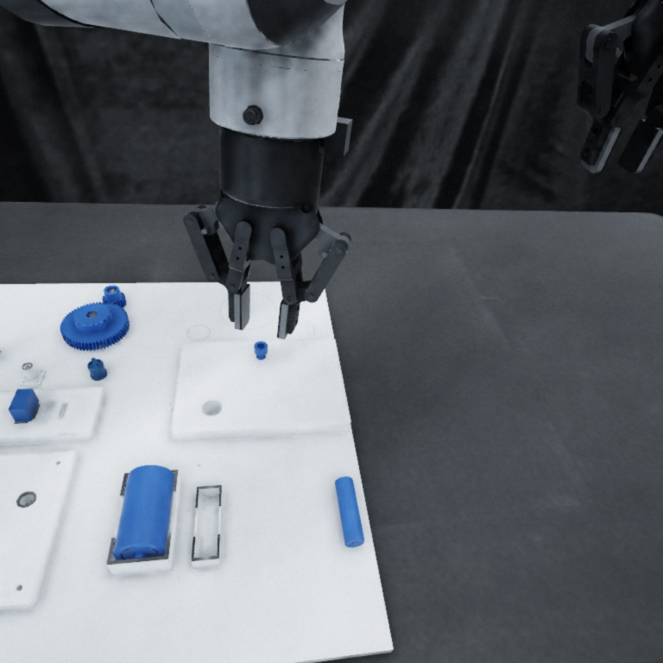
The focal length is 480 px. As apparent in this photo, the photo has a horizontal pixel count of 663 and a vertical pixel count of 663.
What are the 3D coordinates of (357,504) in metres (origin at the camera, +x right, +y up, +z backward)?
(0.021, -0.136, -0.379)

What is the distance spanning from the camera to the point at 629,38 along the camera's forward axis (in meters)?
0.344

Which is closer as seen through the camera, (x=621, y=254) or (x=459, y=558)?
(x=459, y=558)

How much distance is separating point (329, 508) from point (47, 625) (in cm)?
19.6

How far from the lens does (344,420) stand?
0.420 meters

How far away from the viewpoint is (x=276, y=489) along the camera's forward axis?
38.3cm

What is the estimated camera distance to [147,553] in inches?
12.71

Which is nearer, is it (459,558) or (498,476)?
(459,558)

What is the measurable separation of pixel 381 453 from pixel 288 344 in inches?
5.50

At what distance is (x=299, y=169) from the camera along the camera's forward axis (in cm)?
33.1

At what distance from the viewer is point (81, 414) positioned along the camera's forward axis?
0.407 meters

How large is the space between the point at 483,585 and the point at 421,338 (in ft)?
0.837

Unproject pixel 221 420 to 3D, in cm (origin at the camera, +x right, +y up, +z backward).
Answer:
(-9.3, -7.5, -40.9)

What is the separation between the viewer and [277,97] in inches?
11.60

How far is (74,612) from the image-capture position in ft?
1.013

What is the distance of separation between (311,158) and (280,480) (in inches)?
9.70

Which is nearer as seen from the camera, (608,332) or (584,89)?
(584,89)

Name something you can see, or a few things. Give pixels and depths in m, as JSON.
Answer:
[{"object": "large blue cylinder", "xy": [142, 520], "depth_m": 0.322}, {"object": "large blue gear", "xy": [113, 331], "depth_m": 0.479}, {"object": "thin blue cylinder", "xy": [350, 516], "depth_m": 0.356}]
